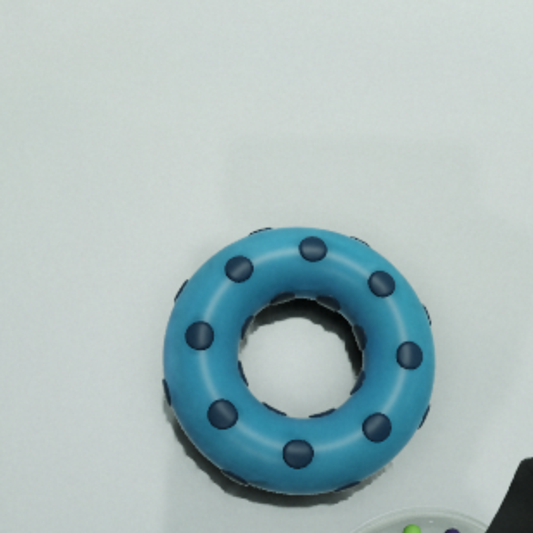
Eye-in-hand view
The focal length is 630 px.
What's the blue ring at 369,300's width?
Approximately 9.4 centimeters
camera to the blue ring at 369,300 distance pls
Approximately 21.8 centimeters
